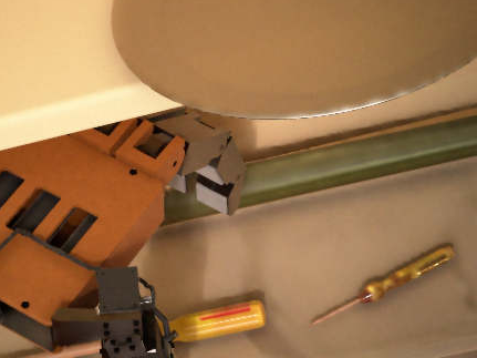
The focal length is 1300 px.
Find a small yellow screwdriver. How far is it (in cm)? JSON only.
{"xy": [408, 274], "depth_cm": 95.2}
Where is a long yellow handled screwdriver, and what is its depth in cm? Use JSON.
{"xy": [194, 329], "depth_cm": 96.0}
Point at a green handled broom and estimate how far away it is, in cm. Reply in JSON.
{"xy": [323, 176], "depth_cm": 102.6}
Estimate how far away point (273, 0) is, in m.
0.78
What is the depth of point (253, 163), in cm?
104.1
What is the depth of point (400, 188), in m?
1.03
